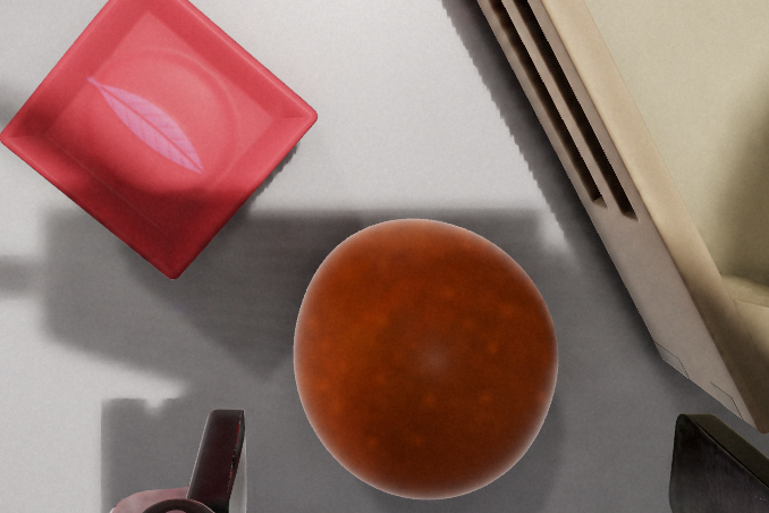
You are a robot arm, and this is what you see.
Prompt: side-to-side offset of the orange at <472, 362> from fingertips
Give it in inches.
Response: 0.3 to the right

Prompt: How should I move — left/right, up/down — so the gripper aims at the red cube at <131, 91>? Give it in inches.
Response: 2.8 to the left, 2.8 up

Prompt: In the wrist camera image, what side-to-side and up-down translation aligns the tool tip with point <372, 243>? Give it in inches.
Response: 0.5 to the left, 1.3 up

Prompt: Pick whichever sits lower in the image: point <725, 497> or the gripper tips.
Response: point <725, 497>

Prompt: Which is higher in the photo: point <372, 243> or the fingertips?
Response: point <372, 243>

